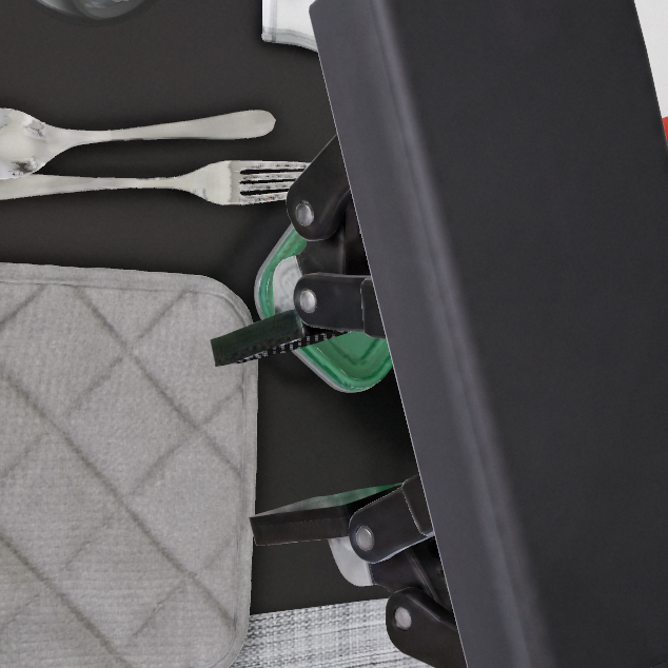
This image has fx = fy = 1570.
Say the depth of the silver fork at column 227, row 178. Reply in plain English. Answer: Somewhere near 79.9 cm.
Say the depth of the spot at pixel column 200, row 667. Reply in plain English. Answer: Somewhere near 78.8 cm.
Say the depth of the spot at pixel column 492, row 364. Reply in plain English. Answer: Somewhere near 18.5 cm.
